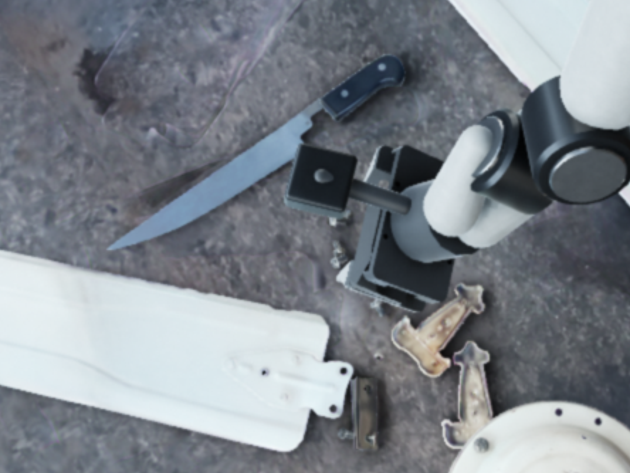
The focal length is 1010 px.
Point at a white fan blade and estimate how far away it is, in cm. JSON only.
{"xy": [197, 350], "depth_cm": 87.8}
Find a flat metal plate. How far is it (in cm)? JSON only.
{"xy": [369, 428], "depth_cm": 86.8}
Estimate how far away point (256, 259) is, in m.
0.912
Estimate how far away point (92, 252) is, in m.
0.903
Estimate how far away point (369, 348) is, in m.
0.895
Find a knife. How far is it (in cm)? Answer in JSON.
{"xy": [241, 168], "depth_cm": 93.2}
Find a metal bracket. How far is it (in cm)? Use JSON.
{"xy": [430, 335], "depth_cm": 89.5}
